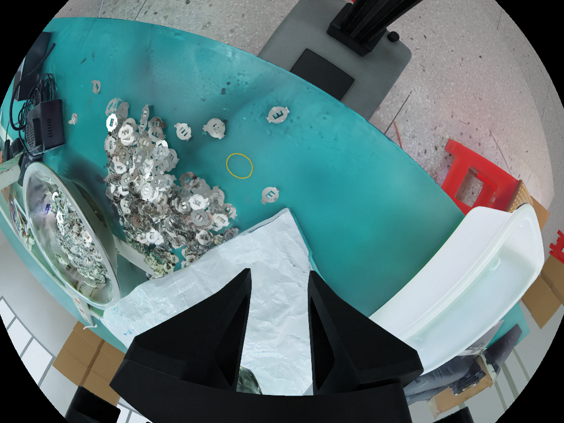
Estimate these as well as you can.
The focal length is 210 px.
Length of the straight line joining the flat silver disc near (x=270, y=120) and the white plastic bin near (x=478, y=248)? (in centimetres) A rough figure will do.
27 centimetres

Which one is more in the foreground, pixel (x=373, y=30) or the black box near (x=59, y=138)?
The black box near (x=59, y=138)

Distance of the flat silver disc near (x=270, y=120) from the lens? (in centimetres) A rough figure will do.
18 centimetres

Is the white plastic bin near (x=478, y=248) less than 7 centimetres away from where the picture was taken?
No

What's the range from the camera to pixel (x=228, y=374)? (in centimetres) A rough figure will do.
7 centimetres

